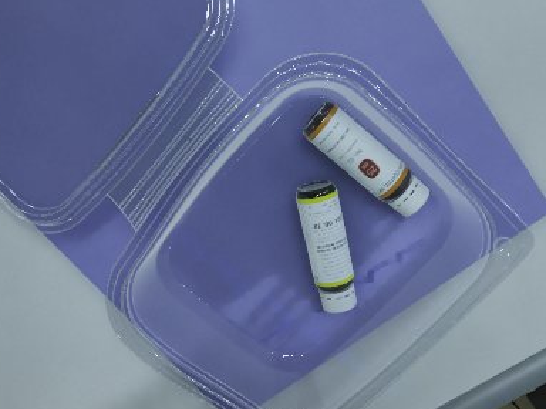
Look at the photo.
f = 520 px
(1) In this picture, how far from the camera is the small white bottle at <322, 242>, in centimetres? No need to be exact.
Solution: 30
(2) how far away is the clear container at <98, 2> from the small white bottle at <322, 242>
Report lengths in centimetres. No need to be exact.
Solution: 17
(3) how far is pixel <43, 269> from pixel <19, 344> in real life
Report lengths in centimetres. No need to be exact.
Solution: 6
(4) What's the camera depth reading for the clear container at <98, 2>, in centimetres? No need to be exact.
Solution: 27
